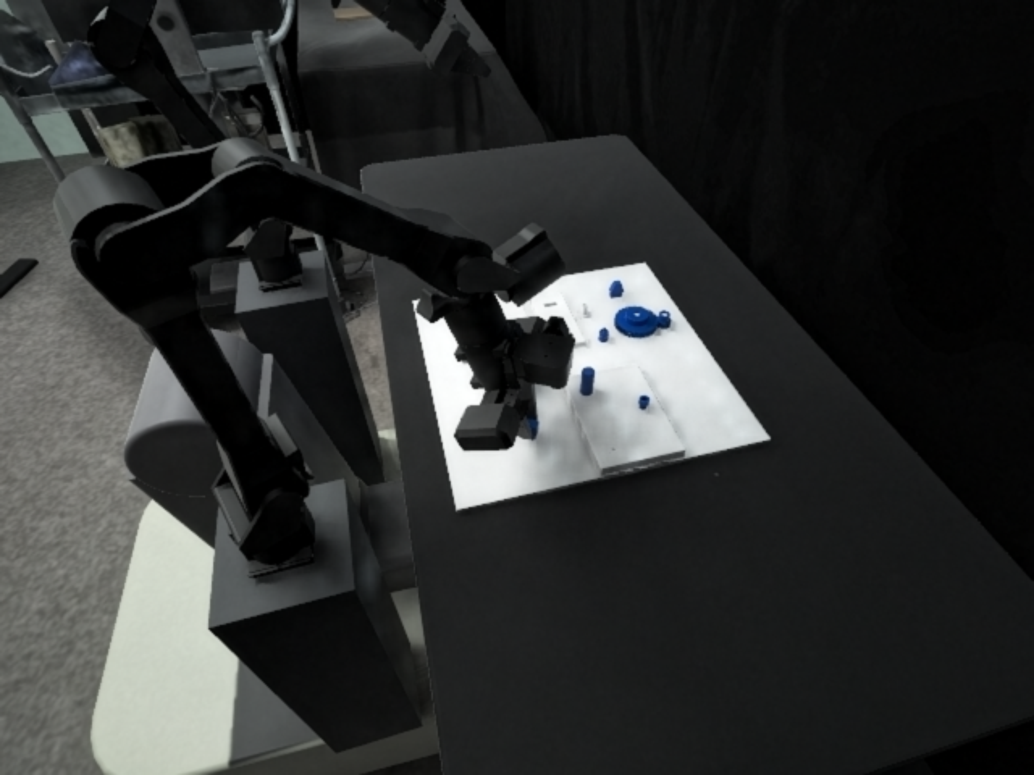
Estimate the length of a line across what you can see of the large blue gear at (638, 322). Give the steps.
Physical span ≈ 6.2 cm
Endpoints: (615, 317), (657, 327)
Apparent span = √((657 - 615)² + (327 - 317)²) = 43 px
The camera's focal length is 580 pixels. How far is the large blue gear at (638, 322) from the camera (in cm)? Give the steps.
Distance = focal length × physical span / apparent span = 580 × 6.2 / 43 = 83.6 cm
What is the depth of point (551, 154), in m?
1.250
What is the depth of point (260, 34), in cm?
147.4
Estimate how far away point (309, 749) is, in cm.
95.0
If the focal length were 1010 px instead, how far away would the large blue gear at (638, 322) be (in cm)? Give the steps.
Distance = focal length × physical span / apparent span = 1010 × 6.2 / 43 = 145.6 cm
